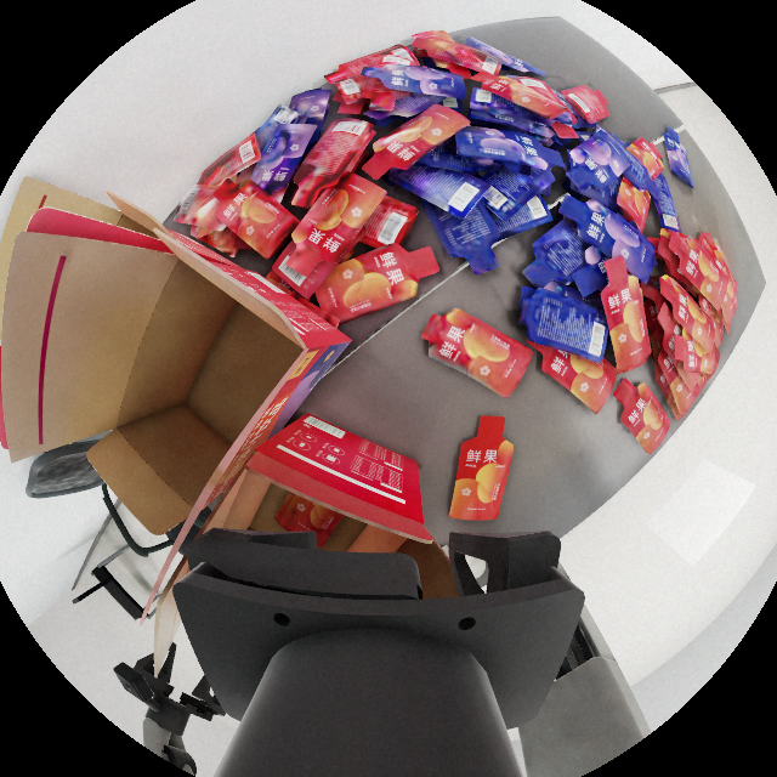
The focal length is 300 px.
In image terms, is the blue sachet seen at (475, 226) left of the end effector?
1: No 2: Yes
1: No
In image terms, is the surface at (608, 351) left of the end effector?
1: No 2: Yes
1: No
In image terms, is the surface at (61, 443) left of the end effector?
1: Yes 2: No
1: Yes
In image terms, is the surface at (203, 221) left of the end effector?
1: Yes 2: No
1: Yes
How far ahead of your fingertips is the surface at (61, 443), counting only the way the gripper faces, in meters?
0.018m.
What's the remaining forward stroke to the blue sachet seen at (475, 226)?
1: 0.351m 2: 0.130m 3: 0.213m
2: 0.130m
